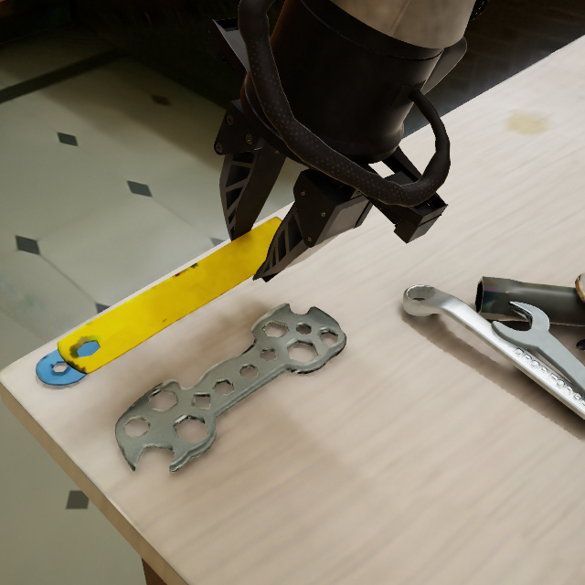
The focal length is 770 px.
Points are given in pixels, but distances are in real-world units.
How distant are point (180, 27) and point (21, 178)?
0.61 metres

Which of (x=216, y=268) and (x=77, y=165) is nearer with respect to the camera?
(x=216, y=268)

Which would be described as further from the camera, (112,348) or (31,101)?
(31,101)

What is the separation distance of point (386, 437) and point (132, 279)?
1230mm

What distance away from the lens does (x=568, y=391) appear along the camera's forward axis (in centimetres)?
40.1

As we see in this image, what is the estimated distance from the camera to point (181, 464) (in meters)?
0.37

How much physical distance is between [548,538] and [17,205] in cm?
159.0

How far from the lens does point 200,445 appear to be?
37.9 cm

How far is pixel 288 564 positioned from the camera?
33.9 cm

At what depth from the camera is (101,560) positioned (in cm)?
111.3

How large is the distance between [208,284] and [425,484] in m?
0.15

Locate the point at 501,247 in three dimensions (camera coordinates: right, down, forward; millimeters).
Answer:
(137, -30, 508)

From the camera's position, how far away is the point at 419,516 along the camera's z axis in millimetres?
359

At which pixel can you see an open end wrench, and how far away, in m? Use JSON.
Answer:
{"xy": [532, 336], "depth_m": 0.420}

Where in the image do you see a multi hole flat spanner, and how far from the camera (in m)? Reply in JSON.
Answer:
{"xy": [159, 423], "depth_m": 0.389}

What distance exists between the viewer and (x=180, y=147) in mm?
1925

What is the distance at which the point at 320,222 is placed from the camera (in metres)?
0.36

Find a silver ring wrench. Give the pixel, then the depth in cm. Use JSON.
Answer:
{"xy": [484, 332], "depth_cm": 42.5}

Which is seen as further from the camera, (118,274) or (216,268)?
(118,274)

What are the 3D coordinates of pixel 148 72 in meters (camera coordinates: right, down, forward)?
(-0.412, -0.630, 2.209)
